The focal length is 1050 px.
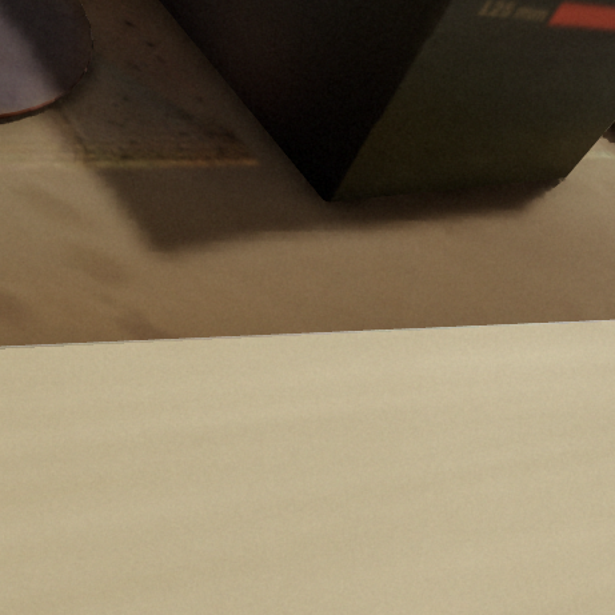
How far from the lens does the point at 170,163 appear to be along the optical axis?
0.851 feet

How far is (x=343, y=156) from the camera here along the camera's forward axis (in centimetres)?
27.0

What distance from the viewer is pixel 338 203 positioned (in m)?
0.28

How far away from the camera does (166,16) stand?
31.6 centimetres

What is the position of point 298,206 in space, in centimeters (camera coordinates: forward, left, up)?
(27.2, 0.3, 2.6)

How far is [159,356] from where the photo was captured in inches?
5.92

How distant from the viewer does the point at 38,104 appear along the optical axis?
0.25m

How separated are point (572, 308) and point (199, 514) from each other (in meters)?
0.19

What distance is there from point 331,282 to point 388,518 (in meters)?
0.11

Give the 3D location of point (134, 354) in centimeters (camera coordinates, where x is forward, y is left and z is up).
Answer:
(14.8, 2.5, -0.7)

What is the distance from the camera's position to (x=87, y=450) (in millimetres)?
131

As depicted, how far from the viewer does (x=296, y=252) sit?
0.26 m

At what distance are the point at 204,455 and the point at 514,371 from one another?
72 mm

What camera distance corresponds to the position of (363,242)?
0.897 ft

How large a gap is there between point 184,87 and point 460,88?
0.07 metres

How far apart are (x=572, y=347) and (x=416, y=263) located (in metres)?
0.08

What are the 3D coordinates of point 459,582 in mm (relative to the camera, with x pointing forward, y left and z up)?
(144, -21, -38)
